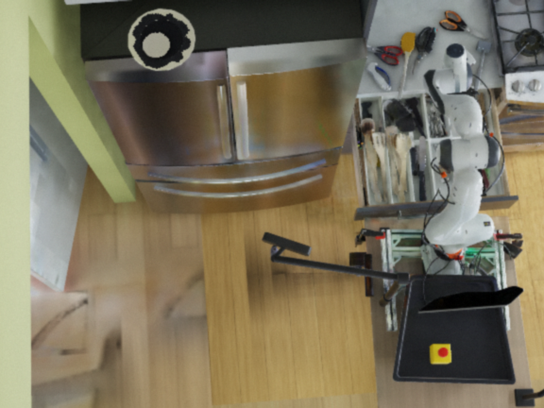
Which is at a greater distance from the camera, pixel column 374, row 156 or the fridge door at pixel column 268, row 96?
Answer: pixel column 374, row 156
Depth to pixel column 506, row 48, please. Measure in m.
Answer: 3.67
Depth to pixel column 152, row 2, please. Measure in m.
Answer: 2.76
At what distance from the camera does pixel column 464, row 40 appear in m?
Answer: 3.65
